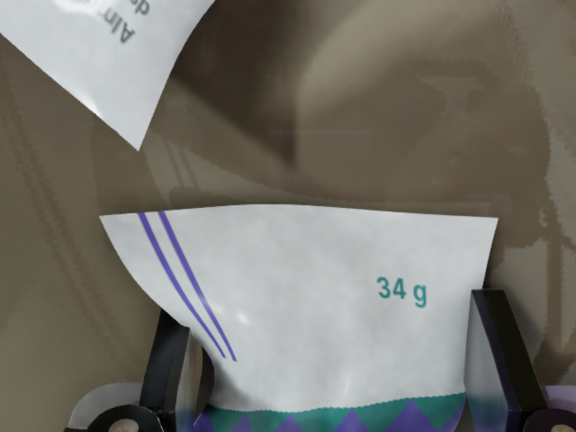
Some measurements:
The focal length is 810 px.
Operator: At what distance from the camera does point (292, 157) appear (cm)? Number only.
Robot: 16
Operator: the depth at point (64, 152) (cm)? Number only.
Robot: 16
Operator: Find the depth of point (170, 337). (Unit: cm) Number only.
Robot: 15
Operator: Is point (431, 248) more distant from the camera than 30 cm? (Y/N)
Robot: N.
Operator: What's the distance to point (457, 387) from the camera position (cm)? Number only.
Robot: 17
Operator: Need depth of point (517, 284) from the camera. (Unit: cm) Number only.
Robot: 17
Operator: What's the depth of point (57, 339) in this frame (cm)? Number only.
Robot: 18
